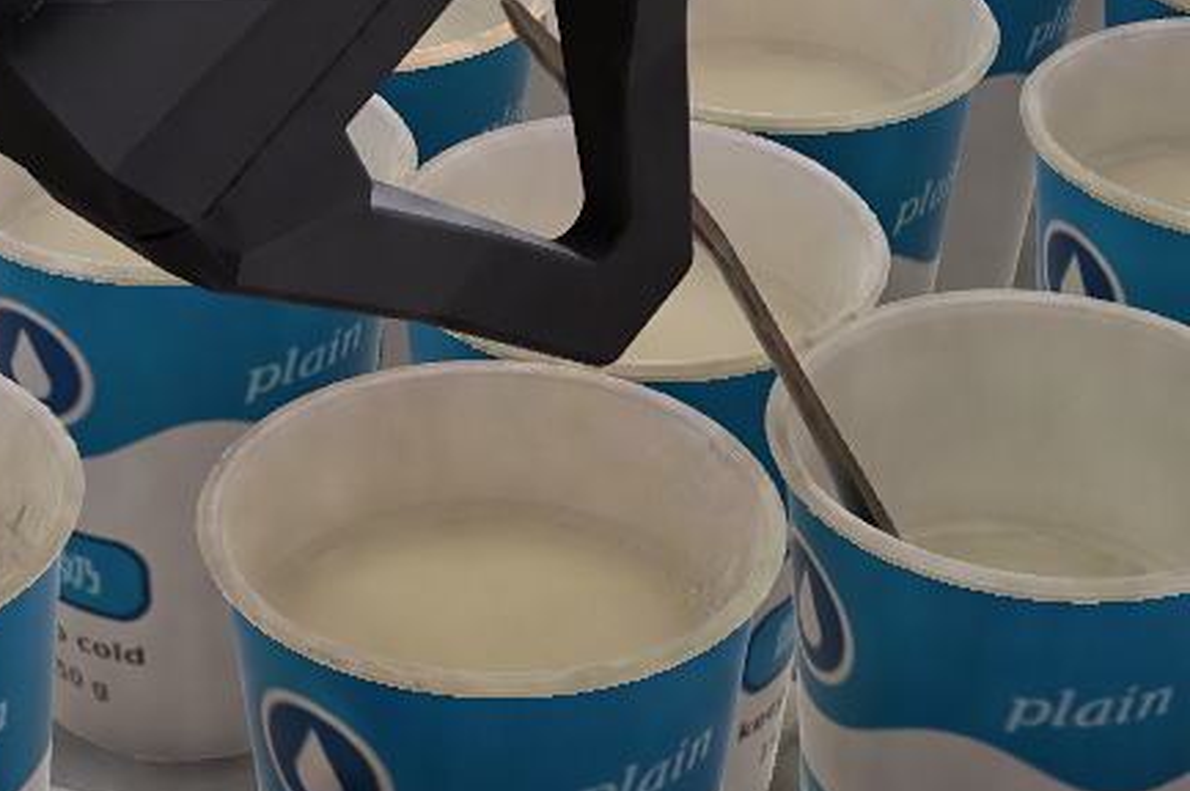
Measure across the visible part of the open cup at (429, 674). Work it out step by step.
True size ~ 6.0 cm
Edges: (239, 674), (742, 674)
Apparent size = 742 - 239 = 503 px
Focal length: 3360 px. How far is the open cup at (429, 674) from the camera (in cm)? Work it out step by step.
Distance from the camera = focal length * true size / apparent size = 3360 * 6.0 / 503 = 40.1 cm
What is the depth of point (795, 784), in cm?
50.6
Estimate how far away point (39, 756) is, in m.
0.420
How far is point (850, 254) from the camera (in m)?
0.474
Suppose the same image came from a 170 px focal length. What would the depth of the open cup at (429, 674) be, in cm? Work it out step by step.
Distance from the camera = focal length * true size / apparent size = 170 * 6.0 / 503 = 2.0 cm
